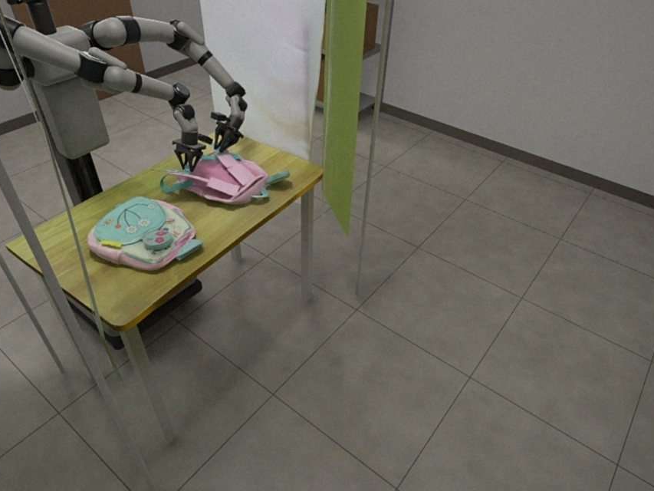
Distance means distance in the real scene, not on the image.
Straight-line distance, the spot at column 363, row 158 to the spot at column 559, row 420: 6.9 feet.
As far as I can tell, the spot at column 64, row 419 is 6.2 feet from the camera.
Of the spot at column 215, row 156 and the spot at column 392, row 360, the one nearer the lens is the spot at column 215, row 156.
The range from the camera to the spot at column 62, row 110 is 5.2 feet.
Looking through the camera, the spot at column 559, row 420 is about 6.4 feet away.
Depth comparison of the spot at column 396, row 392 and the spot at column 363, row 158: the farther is the spot at column 363, row 158.
